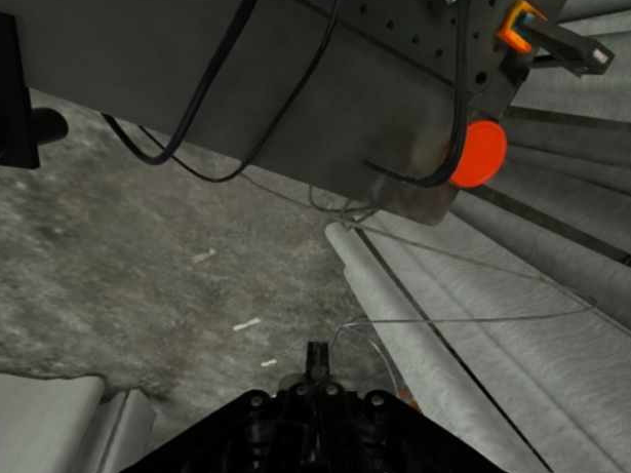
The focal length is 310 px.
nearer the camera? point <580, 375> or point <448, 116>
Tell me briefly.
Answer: Point <448, 116>, it seems.
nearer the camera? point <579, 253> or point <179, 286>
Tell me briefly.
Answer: Point <579, 253>, it seems.
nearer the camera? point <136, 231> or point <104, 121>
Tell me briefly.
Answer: Point <104, 121>, it seems.
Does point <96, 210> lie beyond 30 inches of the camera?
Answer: Yes.
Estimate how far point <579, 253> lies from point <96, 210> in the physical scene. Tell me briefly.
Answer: My estimate is 54.4 inches.
